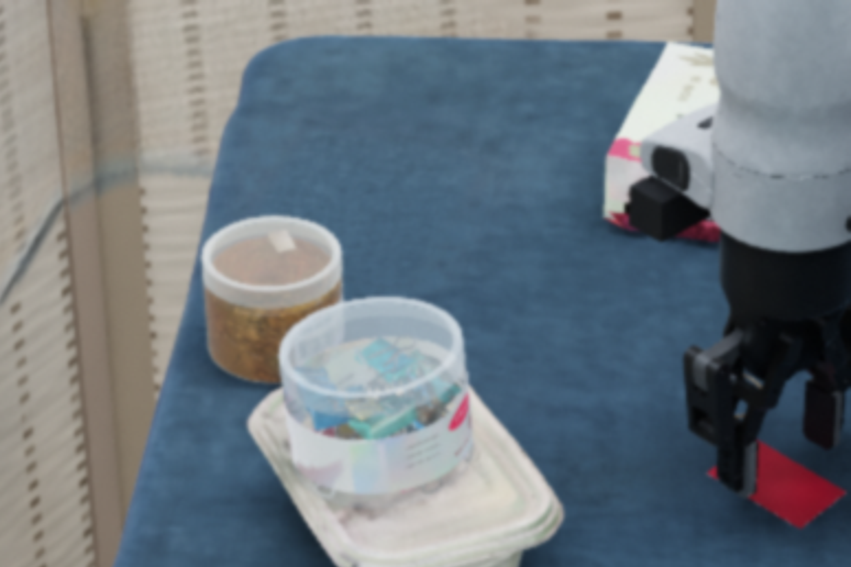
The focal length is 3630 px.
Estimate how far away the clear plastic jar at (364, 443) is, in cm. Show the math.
Real size ≈ 9.8 cm
Opposite edges: (290, 455), (472, 428)
Size in the image = √((472 − 290)² + (455 − 428)²) = 184 px
Distance = focal length × real size / size in the image = 3630 × 9.8 / 184 = 193.3 cm
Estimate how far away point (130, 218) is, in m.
2.810
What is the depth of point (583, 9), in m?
2.737
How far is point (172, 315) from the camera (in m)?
2.866
